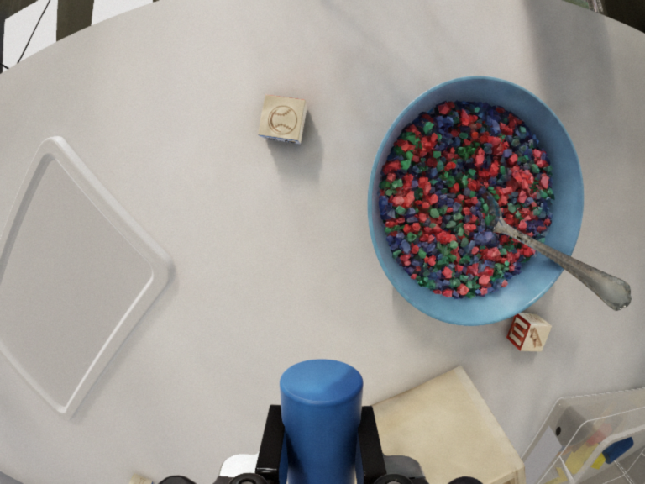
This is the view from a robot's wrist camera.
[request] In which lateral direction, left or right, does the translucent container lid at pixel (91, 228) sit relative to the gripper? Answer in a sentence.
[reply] In the photo, the translucent container lid at pixel (91, 228) is found to the left of the gripper.
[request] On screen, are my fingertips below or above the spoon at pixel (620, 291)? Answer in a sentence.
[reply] The fingertips appear below the spoon at pixel (620, 291) in the frame.
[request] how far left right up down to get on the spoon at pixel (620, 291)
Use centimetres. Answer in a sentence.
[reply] You point straight at the spoon at pixel (620, 291) after moving 23.9cm right and 2.1cm up.
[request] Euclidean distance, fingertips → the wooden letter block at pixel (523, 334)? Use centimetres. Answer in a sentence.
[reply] The wooden letter block at pixel (523, 334) lies roughly 24.5cm from the fingertips.
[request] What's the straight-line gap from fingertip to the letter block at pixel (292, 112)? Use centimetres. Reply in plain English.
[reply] Distance from the fingertips to the letter block at pixel (292, 112): 19.5cm.
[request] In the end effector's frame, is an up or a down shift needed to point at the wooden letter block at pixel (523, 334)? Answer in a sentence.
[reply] In the tool frame, pointing straight at the wooden letter block at pixel (523, 334) requires the gripper to move down.
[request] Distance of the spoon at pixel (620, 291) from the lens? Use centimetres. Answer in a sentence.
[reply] The spoon at pixel (620, 291) appears at a camera distance of 18.7cm.
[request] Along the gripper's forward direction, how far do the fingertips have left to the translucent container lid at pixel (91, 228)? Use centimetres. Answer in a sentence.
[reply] The remaining forward travel before the fingers are even with the translucent container lid at pixel (91, 228) is 15.9cm.
